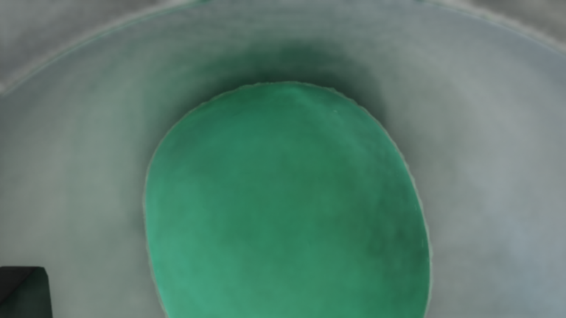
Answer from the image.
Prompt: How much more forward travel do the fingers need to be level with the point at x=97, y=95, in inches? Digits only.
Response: 0.6

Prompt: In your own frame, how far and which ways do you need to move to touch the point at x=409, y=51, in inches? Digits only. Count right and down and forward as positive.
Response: [0.8, -1.6, 0.7]

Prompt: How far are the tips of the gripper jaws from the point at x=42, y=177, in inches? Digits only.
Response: 2.4

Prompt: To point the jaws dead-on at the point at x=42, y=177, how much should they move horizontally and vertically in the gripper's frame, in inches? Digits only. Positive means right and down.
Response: [-2.2, -0.6]

